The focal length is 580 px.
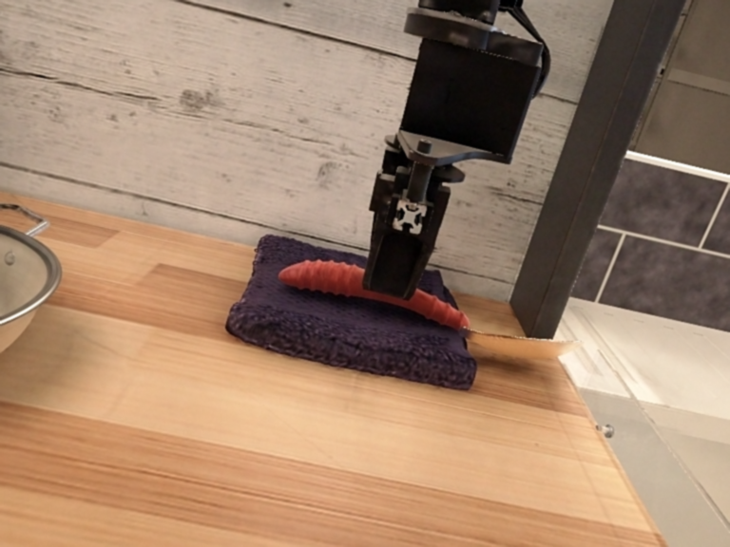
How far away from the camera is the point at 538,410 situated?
236mm

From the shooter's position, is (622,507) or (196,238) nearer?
(622,507)

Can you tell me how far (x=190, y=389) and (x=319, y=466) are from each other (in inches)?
2.11

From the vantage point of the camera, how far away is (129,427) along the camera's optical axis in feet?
0.568

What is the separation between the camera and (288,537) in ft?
0.490

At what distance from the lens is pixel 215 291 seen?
270 millimetres

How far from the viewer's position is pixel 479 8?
0.685 feet

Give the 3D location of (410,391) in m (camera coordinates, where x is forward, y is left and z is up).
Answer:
(0.227, -0.018, -0.046)

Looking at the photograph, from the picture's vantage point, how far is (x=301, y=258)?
303 millimetres

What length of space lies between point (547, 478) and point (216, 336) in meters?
0.134

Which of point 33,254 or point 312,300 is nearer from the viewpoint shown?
point 33,254

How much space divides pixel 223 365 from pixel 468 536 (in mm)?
104

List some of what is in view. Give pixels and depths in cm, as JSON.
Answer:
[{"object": "spoon", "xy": [334, 279], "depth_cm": 25.2}]

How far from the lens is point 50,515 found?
0.458 ft

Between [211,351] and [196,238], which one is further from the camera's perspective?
[196,238]

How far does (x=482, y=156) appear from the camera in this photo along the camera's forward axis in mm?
222

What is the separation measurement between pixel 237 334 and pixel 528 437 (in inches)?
4.69

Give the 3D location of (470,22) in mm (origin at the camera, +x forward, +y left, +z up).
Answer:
(205, -37, 89)
